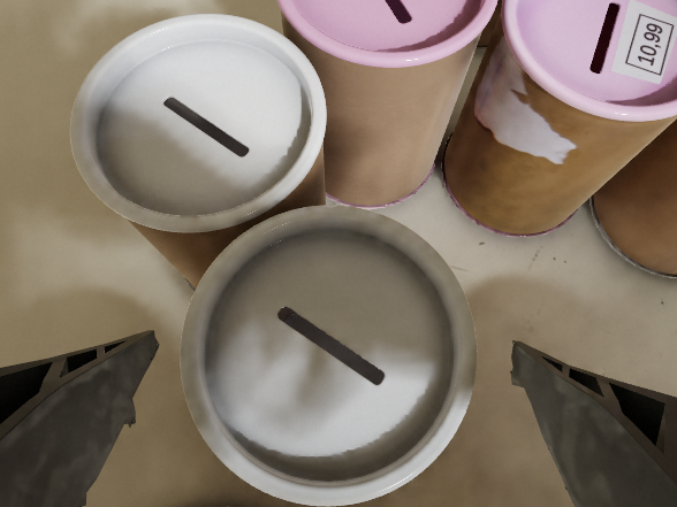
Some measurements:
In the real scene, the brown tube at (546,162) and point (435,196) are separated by 0.077 metres, point to point.
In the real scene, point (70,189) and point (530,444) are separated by 0.242 metres, point to point.
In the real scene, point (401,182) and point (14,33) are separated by 0.231 metres, point to point.
